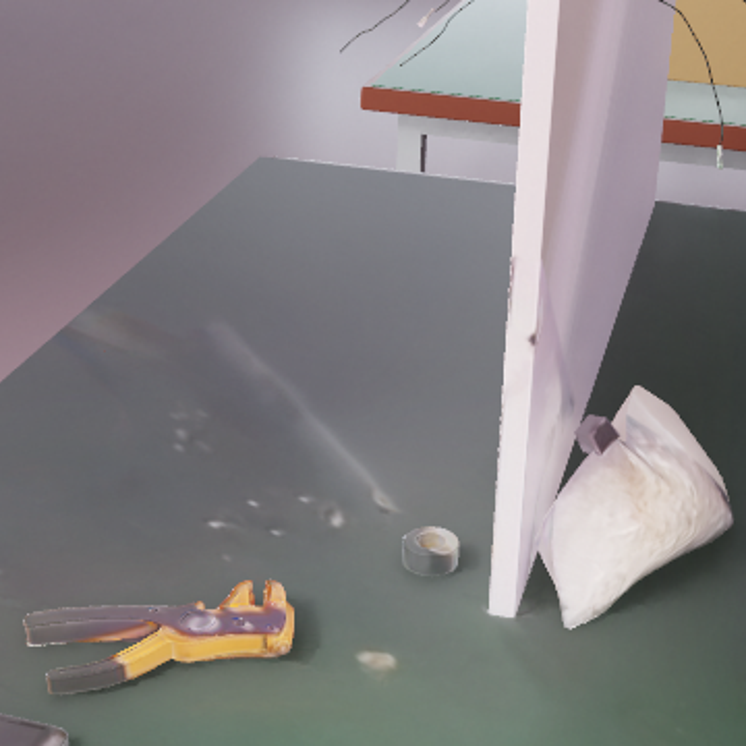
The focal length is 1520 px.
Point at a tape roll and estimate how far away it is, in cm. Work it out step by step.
Pixel: (417, 556)
Endpoints: (402, 551), (457, 551)
Size in pixels = 457 - 402 = 55 px
Real size: about 4.0 cm
Distance = focal length * real size / size in pixels = 1520 * 4.0 / 55 = 110.5 cm
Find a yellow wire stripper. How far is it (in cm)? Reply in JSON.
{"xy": [199, 630], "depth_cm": 100.3}
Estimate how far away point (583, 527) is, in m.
1.085
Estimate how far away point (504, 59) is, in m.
2.645
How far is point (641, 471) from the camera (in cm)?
109.3
